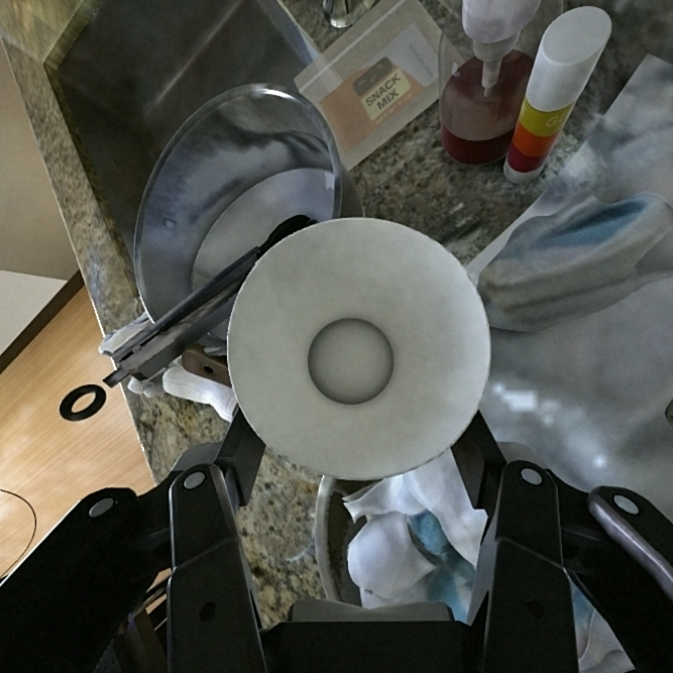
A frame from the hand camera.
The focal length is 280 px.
Input: am i left of the white cup at 372,380
(A) Yes (B) No
Output: A
Input: Which of the two, the small glue stick at 567,48 or pixel 525,193, is closer to the fingers of the gripper?
(A) pixel 525,193 (B) the small glue stick at 567,48
Output: B
Input: Which gripper-frame move puts the fingers right at pixel 538,254?
(A) 10.9 cm to the right / 4.6 cm up / 6.8 cm forward (B) 10.9 cm to the left / 4.6 cm up / 6.8 cm forward (C) 10.9 cm to the right / 4.6 cm down / 6.8 cm forward (D) 10.9 cm to the left / 4.6 cm down / 6.8 cm forward
Output: A
